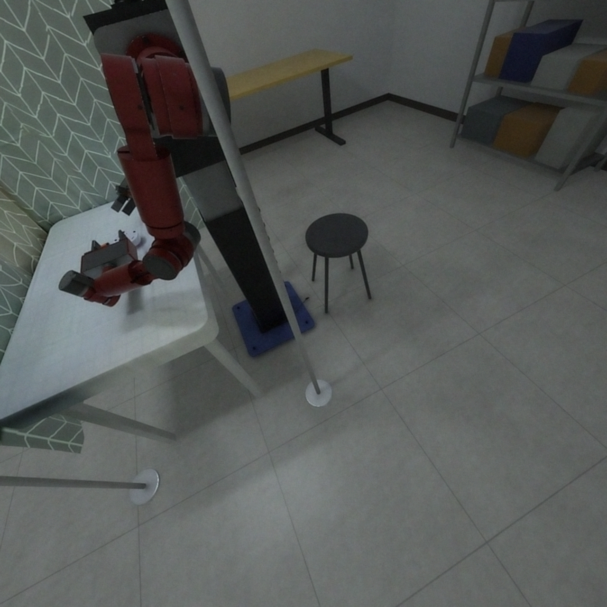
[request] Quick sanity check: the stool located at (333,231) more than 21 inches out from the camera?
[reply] Yes
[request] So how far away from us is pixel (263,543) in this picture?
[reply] The z-distance from the camera to pixel (263,543) is 38.1 inches.
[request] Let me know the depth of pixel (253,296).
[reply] The camera sees pixel (253,296) at a depth of 50.4 inches.
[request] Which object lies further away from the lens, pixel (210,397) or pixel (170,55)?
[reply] In terms of distance to the camera, between pixel (210,397) and pixel (170,55) the larger belongs to pixel (210,397).
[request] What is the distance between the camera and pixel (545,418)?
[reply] From the viewpoint of this photo, pixel (545,418) is 41.7 inches away.
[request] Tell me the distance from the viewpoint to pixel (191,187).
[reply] From where the picture was taken, pixel (191,187) is about 32.6 inches away.
